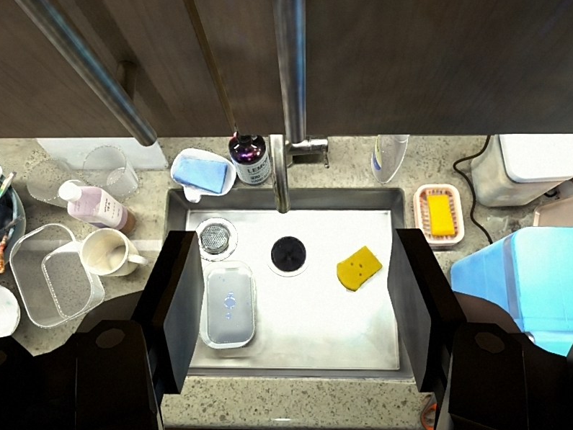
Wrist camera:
the yellow sponge near (x=351, y=271) ↔ the clear container near (x=63, y=273) distance (cm):
64
the yellow sponge near (x=351, y=271) behind the spot at pixel (x=489, y=364) (depth) (cm):
93
the small tray near (x=423, y=224) depth (from camera) (cm):
86
camera-to-clear container near (x=63, y=273) distance (cm):
89
